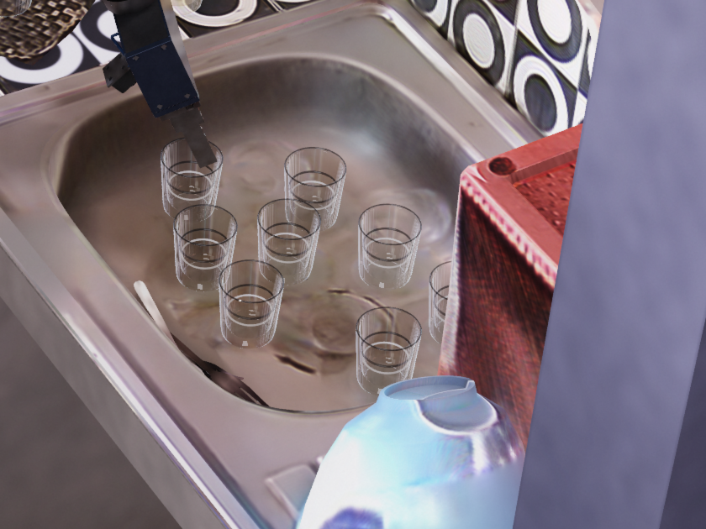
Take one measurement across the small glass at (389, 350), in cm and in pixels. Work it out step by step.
Actual size ≈ 5.3 cm
Endpoints: (356, 351), (417, 350)
Apparent size = √((417 - 356)² + (351 - 350)²) = 61 px
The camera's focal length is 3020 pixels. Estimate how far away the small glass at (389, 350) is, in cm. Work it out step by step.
Depth = focal length × actual size / apparent size = 3020 × 5.3 / 61 = 262.4 cm
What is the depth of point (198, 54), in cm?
285.6
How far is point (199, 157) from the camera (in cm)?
270.0
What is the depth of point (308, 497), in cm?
237.5
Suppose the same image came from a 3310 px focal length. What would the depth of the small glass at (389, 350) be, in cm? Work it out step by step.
Depth = focal length × actual size / apparent size = 3310 × 5.3 / 61 = 287.6 cm
